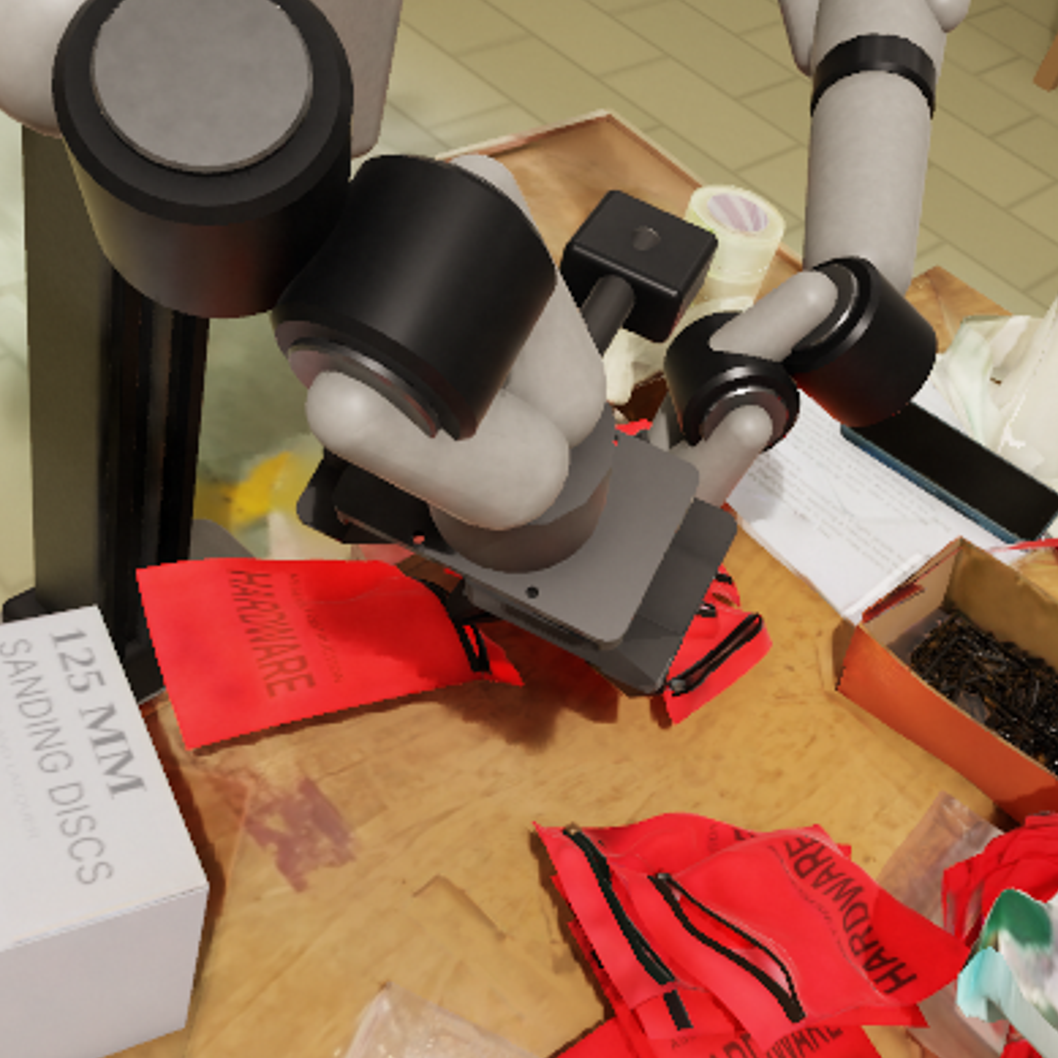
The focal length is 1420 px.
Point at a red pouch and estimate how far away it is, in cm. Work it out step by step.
Position in the image: (270, 632)
Endpoints: (158, 660), (445, 604)
Size in pixels = sqrt((445 - 158)^2 + (660 - 604)^2) = 292 px
Real size: about 15.6 cm
Depth = focal length * real size / size in pixels = 1420 * 15.6 / 292 = 75.9 cm
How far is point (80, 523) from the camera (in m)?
1.233
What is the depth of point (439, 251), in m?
0.330
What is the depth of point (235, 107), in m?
0.300
